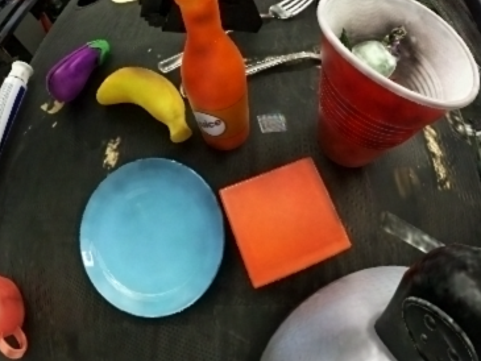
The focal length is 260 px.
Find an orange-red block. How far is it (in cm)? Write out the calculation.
Location: (295, 237)
Edges: (264, 172), (303, 268)
Apparent span = √((303 - 264)² + (268 - 172)²) = 104 px
Real span ≈ 4.7 cm
Depth = focal length · real span / apparent span = 260 · 4.7 / 104 = 11.8 cm
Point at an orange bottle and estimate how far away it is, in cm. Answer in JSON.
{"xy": [206, 73], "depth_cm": 10.5}
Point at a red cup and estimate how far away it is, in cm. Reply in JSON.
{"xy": [385, 110], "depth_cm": 8.8}
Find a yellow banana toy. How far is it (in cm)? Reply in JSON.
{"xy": [145, 83], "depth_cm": 16.3}
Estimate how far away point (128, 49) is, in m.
0.218
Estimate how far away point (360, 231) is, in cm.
15.4
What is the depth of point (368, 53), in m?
0.113
